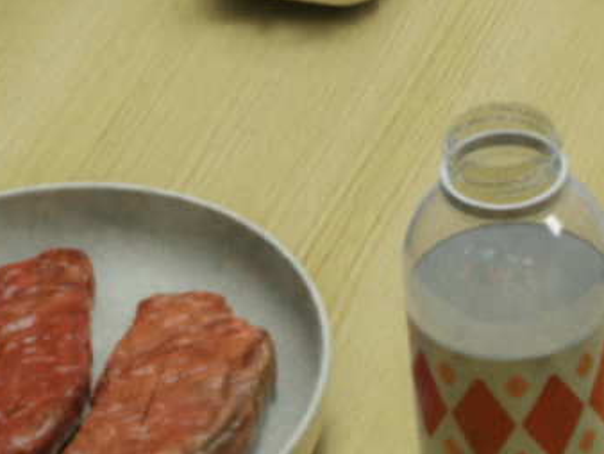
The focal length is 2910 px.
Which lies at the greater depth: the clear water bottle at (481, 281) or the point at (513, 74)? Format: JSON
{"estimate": "point at (513, 74)"}
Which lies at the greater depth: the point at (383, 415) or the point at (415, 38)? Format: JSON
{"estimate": "point at (415, 38)"}
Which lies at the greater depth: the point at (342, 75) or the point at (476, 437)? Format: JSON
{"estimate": "point at (342, 75)"}
